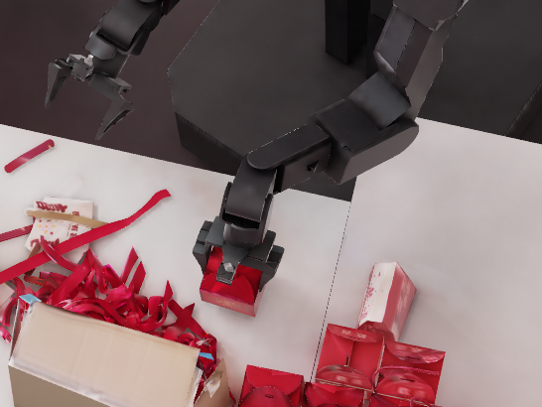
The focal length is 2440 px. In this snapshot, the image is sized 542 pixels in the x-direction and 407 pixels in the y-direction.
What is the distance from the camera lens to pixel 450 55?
4687 millimetres

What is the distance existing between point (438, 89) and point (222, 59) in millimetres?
418

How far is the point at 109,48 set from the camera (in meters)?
3.958

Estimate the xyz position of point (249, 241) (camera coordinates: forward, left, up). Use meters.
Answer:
(3.852, 0.034, -0.060)

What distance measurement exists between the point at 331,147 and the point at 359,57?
79.3cm

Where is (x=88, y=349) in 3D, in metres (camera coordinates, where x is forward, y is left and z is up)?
(3.807, 0.284, -0.229)

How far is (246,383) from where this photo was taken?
12.818 ft

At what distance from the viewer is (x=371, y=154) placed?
394.4 cm

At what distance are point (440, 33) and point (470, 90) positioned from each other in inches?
34.39

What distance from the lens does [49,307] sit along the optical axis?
3.830 meters

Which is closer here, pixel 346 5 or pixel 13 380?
pixel 13 380

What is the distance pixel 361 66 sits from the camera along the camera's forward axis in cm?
468.4

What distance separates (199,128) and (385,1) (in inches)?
22.42

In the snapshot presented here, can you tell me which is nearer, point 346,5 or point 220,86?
point 346,5

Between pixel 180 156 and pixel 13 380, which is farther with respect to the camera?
pixel 180 156

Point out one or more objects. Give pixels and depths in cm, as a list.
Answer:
- brown cardboard carton (68,383): 379.4 cm
- white printed card (69,230): 407.3 cm

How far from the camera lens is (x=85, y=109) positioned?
4.928m

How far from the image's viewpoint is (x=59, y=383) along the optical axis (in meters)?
3.794
